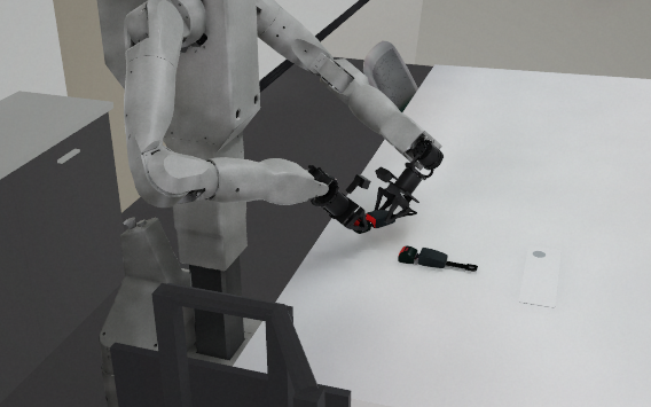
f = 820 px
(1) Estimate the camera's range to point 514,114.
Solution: 3.21m
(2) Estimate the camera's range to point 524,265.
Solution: 2.19m
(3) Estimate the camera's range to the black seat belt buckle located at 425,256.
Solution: 2.17m
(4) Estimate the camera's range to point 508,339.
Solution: 1.90m
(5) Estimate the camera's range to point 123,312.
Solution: 2.56m
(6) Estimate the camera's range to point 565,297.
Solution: 2.05m
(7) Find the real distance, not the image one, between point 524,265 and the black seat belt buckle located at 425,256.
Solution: 0.27m
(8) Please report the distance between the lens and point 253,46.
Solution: 2.24m
